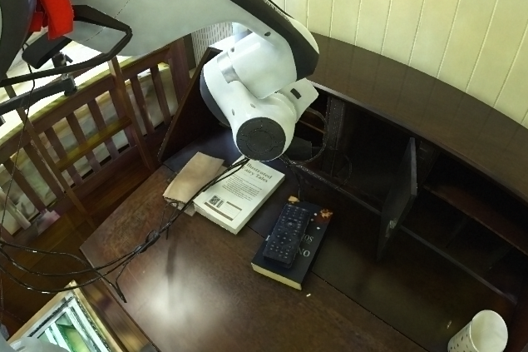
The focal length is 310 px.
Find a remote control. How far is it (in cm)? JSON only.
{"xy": [283, 234], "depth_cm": 61.3}
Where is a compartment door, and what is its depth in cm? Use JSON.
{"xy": [406, 175], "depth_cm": 51.4}
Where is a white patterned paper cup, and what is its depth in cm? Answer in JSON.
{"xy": [477, 345], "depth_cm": 48.0}
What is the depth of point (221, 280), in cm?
63.2
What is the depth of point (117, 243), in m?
0.70
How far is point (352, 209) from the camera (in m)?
0.72
